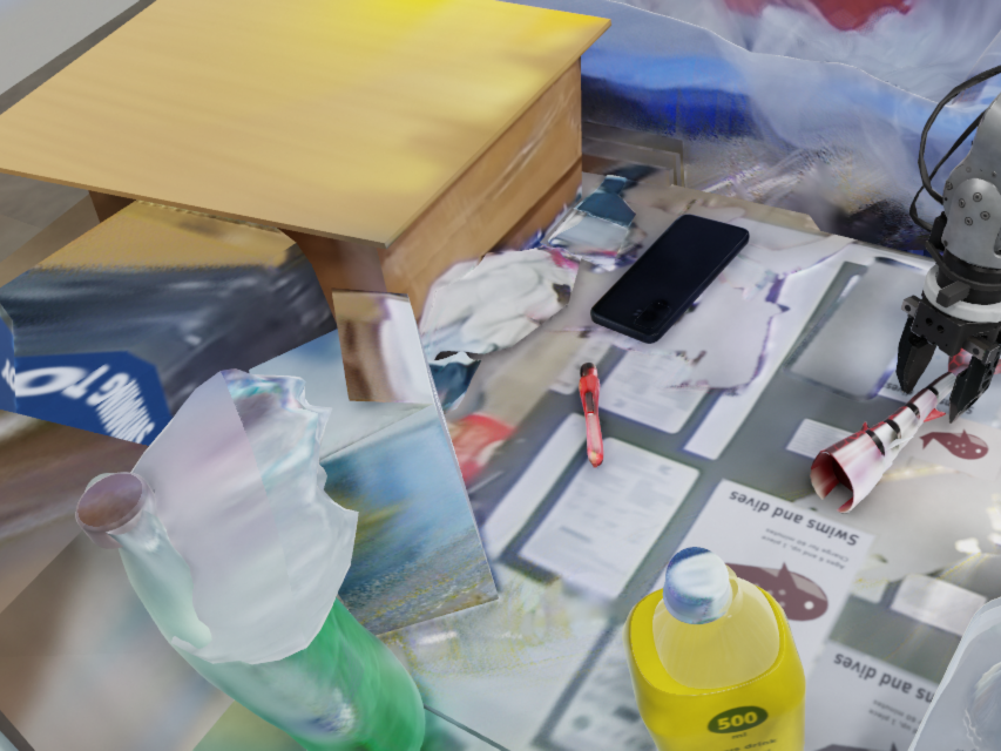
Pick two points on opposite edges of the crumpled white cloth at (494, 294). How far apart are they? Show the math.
Actual size ~ 8.0 cm
Edge pixels: (475, 267), (524, 336)
Size in the image = sqrt((524 - 475)**2 + (336 - 267)**2) = 85 px
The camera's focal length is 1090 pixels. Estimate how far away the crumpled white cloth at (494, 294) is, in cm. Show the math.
Distance = focal length * actual size / size in the image = 1090 * 8.0 / 85 = 102.6 cm
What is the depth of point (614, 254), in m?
1.068
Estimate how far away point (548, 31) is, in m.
1.037
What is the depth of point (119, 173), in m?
0.996
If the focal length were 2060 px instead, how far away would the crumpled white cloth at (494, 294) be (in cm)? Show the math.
Distance = focal length * actual size / size in the image = 2060 * 8.0 / 85 = 193.9 cm
